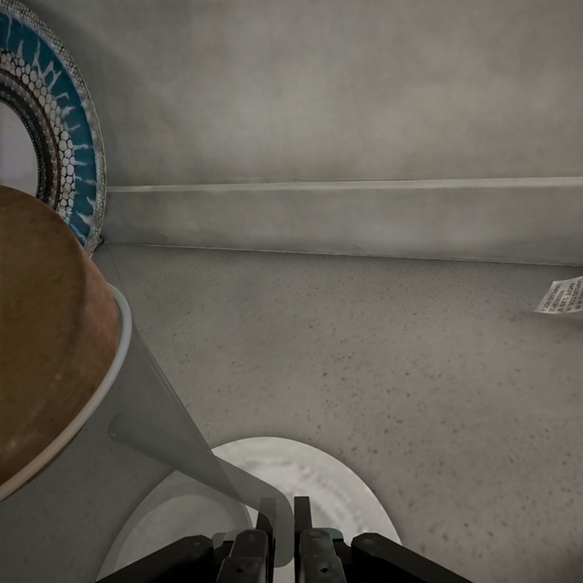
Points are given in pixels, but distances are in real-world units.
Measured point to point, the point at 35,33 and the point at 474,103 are 53 centimetres apart.
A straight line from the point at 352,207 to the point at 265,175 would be 14 centimetres long.
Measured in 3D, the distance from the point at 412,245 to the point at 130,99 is 43 centimetres.
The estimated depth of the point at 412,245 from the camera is 51 centimetres.
